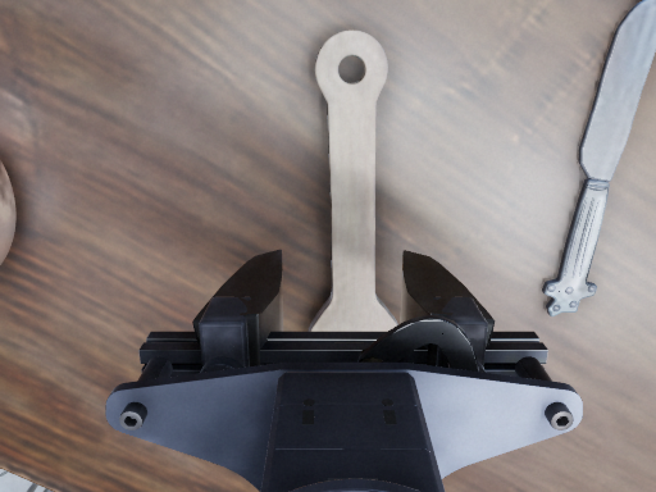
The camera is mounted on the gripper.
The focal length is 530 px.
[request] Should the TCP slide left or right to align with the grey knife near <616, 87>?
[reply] The grey knife near <616, 87>? right.
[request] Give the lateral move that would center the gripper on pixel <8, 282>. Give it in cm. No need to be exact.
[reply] Close to 14 cm left.
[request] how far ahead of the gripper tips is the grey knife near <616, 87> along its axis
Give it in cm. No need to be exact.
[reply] About 3 cm.
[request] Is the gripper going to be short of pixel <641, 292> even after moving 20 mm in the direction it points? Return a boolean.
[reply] true
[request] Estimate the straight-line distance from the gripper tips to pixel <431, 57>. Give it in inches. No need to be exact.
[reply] Looks like 3 in.
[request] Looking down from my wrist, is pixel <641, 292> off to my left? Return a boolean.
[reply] false
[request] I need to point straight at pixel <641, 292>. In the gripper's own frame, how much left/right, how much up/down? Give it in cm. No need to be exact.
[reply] Go 12 cm right and 2 cm down.
